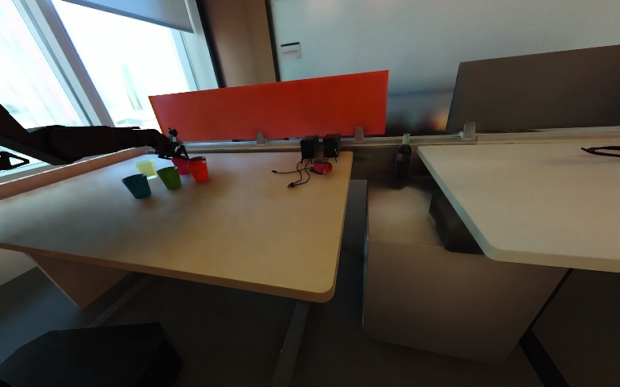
From where the picture was taken, point (266, 155) is about 123.0 cm away.
Comparing the black box at pixel (329, 141) with the green plastic cup at pixel (169, 180), the object at greater depth is the black box.
The yellow plastic cup at pixel (144, 168) appears at a camera distance of 98.1 cm.
Seen from the camera, the bottle at pixel (400, 167) lies at a depth of 107.1 cm.
Of the red plastic cup at pixel (199, 171) and point (237, 325), the shallower in depth is the red plastic cup at pixel (199, 171).
